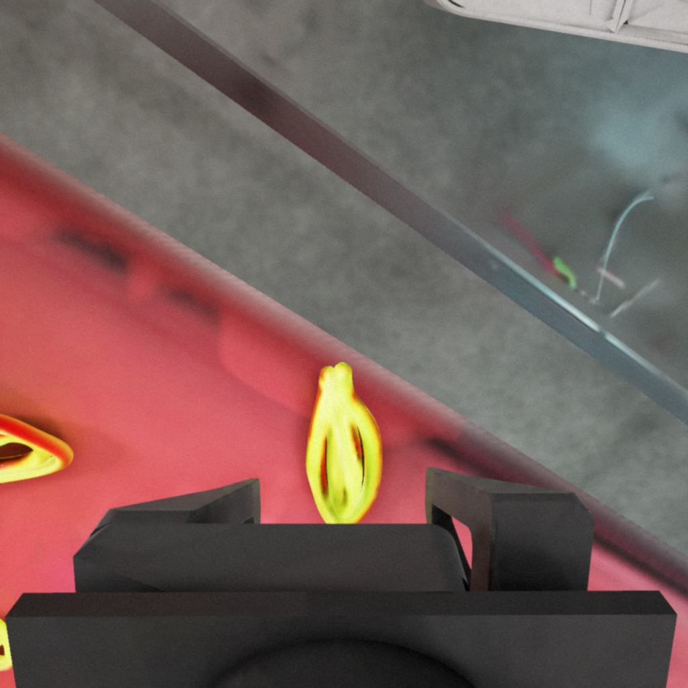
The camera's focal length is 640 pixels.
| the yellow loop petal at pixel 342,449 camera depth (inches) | 9.0 |
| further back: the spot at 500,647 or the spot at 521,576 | spot at 521,576 |
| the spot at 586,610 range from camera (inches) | 3.9 |
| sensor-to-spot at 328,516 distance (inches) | 9.6 |
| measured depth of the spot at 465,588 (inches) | 4.4 |
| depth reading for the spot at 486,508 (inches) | 5.1 |
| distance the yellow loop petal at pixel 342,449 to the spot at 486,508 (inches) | 4.1 |
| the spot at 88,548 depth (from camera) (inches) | 4.6 |
